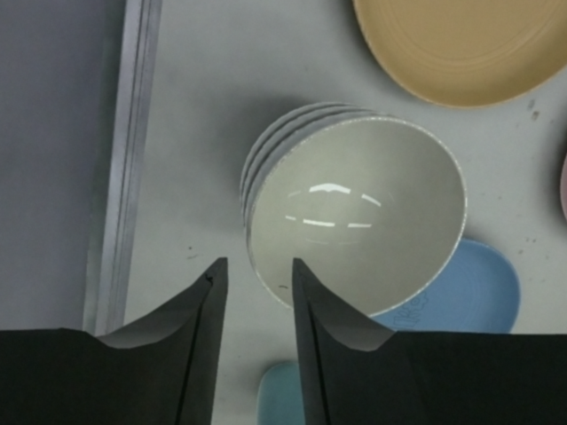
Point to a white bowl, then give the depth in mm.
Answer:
[333, 196], 227 mm

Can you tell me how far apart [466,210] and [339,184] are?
0.075 meters

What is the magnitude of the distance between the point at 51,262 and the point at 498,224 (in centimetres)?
39.2

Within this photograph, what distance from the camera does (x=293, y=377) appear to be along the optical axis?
33.6cm

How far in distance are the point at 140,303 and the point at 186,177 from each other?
13.2 cm

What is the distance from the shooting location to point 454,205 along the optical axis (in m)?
0.186

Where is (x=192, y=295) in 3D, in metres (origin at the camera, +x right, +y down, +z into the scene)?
(-0.026, 0.024, 0.094)

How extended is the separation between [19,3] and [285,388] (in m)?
0.342

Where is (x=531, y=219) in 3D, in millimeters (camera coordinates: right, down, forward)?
(240, 7, 338)

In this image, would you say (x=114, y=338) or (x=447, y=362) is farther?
(x=114, y=338)

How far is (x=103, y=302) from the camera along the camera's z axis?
31.4cm

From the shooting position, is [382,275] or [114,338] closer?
[114,338]

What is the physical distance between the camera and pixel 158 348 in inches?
2.32

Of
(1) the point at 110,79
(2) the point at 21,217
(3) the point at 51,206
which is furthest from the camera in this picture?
(1) the point at 110,79

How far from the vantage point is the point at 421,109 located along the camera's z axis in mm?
275

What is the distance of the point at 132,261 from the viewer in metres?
0.285

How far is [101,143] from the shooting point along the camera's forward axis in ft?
0.961

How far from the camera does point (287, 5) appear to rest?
0.230 metres
